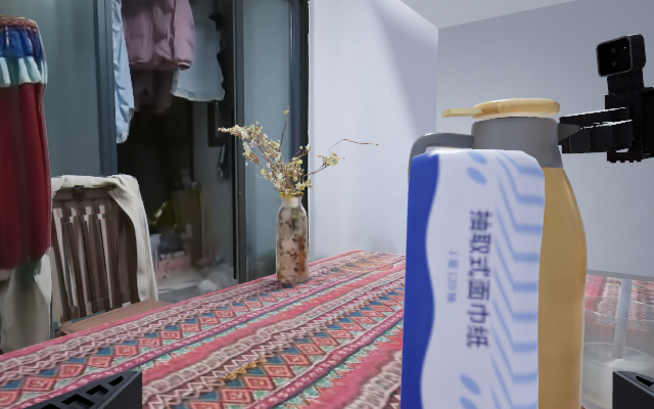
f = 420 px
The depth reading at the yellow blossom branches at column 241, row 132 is 83 cm.
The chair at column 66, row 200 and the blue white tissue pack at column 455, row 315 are 155 cm apart.
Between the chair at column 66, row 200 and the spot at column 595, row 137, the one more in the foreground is the spot at column 595, row 137.
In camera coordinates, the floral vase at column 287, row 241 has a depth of 87 cm.
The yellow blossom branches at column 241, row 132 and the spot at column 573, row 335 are 66 cm apart.
